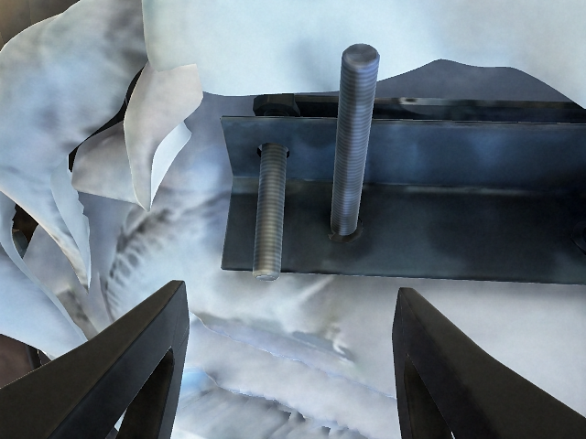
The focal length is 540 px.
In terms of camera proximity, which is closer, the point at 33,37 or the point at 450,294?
the point at 33,37

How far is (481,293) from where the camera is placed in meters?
0.16

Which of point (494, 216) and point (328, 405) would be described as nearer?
point (494, 216)

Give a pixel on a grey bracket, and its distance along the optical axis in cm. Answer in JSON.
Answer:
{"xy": [462, 174], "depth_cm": 16.4}

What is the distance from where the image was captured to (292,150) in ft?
0.52

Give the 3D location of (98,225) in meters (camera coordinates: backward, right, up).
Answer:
(-0.183, -0.066, -0.002)

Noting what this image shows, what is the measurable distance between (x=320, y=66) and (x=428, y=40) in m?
0.03

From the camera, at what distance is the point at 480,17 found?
119 millimetres

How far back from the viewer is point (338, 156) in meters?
0.14

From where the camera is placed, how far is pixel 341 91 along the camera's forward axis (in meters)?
0.12

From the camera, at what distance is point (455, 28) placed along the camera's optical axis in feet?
0.41

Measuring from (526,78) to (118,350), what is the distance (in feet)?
0.48

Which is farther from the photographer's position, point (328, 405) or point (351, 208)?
point (328, 405)

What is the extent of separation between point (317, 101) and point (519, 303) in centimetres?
8.5

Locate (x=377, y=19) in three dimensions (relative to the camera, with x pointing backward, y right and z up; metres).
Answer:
(-0.126, 0.020, 0.047)

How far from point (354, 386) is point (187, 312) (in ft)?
0.31

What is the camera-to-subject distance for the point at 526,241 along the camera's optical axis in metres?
0.16

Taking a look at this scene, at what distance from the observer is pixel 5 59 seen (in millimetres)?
126
